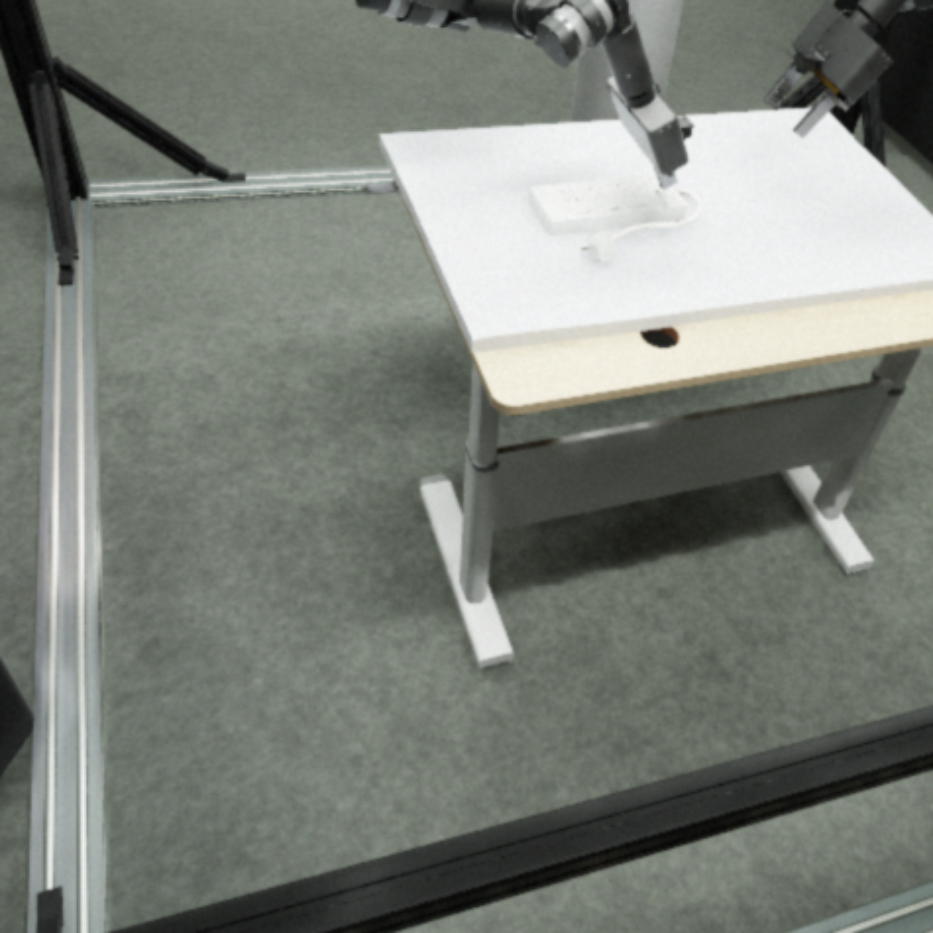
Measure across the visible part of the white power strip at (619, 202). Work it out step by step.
True size ≈ 22.1 cm
Edges: (532, 212), (681, 196)
Size in the image = √((681 − 532)² + (212 − 196)²) = 150 px
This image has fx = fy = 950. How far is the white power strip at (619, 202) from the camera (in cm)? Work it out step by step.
Depth = focal length × true size ÷ size in the image = 950 × 22.1 ÷ 150 = 140.0 cm
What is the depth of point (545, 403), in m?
1.12
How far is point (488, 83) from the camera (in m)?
2.93
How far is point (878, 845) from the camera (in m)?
1.47
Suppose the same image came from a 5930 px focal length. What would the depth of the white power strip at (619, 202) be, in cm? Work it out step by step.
Depth = focal length × true size ÷ size in the image = 5930 × 22.1 ÷ 150 = 873.7 cm
